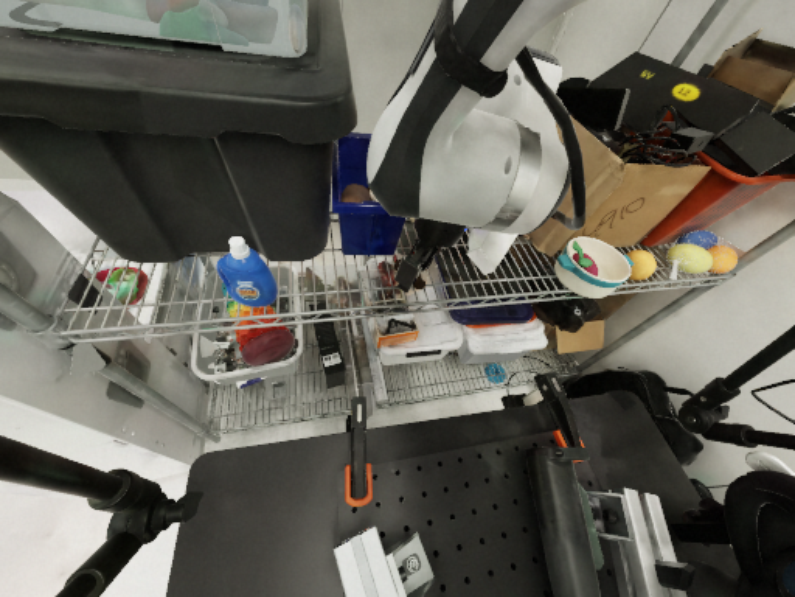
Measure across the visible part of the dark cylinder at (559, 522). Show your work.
True span: about 5.7 cm
Opposite edges: (538, 525), (593, 518)
Span in pixels = sqrt((593 - 538)^2 + (525 - 518)^2) = 55 px
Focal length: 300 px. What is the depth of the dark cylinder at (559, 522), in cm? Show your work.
Distance from the camera = focal length * true span / span in pixels = 300 * 5.7 / 55 = 31.1 cm
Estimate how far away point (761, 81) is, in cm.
62.6
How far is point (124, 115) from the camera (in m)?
0.30
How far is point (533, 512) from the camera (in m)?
0.34
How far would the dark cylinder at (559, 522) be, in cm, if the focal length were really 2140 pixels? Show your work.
Distance from the camera = focal length * true span / span in pixels = 2140 * 5.7 / 55 = 221.8 cm
